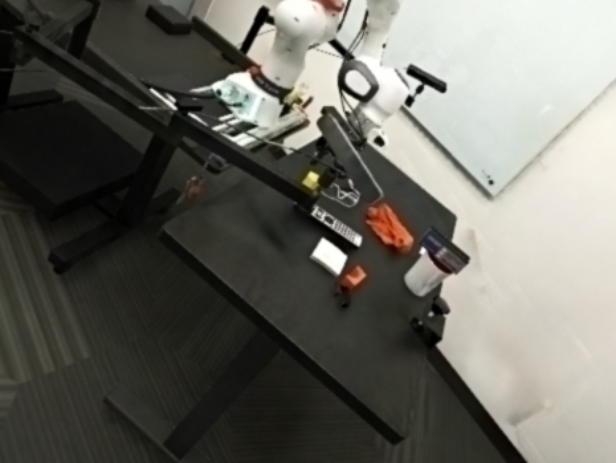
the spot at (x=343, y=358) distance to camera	0.8 m
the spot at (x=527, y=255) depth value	1.7 m
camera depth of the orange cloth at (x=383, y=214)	1.2 m
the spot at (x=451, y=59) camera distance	1.8 m
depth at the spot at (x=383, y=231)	1.2 m
